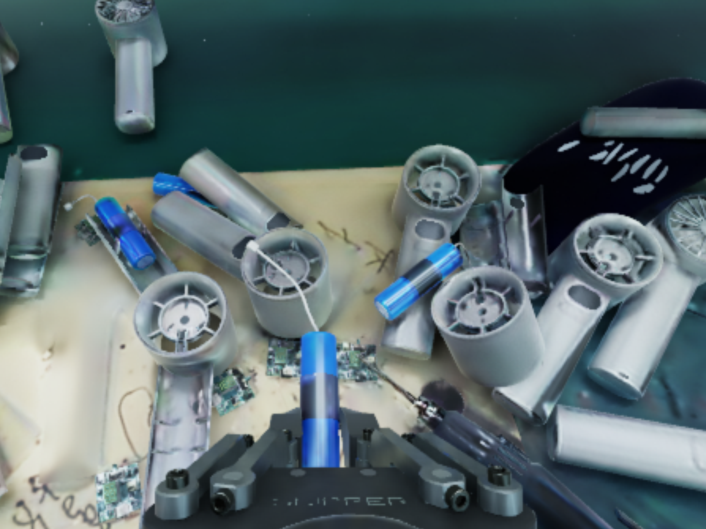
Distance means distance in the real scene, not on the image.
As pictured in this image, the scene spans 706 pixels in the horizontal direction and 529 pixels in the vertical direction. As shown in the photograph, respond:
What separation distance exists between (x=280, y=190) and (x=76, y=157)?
0.617 feet

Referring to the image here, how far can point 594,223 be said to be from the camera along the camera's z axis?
0.338 meters

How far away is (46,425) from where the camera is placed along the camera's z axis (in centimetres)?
27.0

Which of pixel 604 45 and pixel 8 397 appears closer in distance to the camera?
pixel 8 397

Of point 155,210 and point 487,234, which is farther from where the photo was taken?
point 487,234

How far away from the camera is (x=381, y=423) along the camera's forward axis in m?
0.296

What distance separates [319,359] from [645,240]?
24.6cm

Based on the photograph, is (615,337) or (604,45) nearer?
(615,337)

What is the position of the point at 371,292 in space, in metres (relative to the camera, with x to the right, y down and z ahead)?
(0.012, 0.021, 0.344)

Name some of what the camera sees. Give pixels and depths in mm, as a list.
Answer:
- blue battery (319, 376): 216 mm
- open grey fan housing (174, 435): 261 mm

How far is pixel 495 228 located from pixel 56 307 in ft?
1.093

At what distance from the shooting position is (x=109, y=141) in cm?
40.2

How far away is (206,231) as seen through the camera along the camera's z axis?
317 millimetres

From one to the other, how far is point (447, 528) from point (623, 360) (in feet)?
0.838

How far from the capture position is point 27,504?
0.812ft

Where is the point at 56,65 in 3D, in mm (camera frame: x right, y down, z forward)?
(-309, -207, 447)

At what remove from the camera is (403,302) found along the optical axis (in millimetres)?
292

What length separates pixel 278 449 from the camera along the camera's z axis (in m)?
0.140
